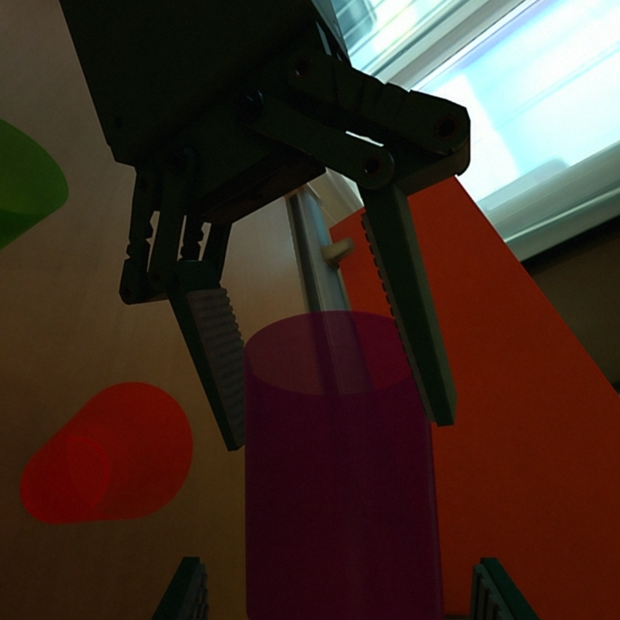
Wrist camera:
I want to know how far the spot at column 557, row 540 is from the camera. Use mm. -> 383 millimeters
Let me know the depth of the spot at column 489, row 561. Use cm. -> 9.4 centimeters
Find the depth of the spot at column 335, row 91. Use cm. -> 9.3 centimeters
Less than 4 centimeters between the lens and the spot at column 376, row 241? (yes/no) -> No
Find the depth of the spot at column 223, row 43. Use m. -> 0.101 meters
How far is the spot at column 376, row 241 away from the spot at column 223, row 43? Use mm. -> 77 millimeters
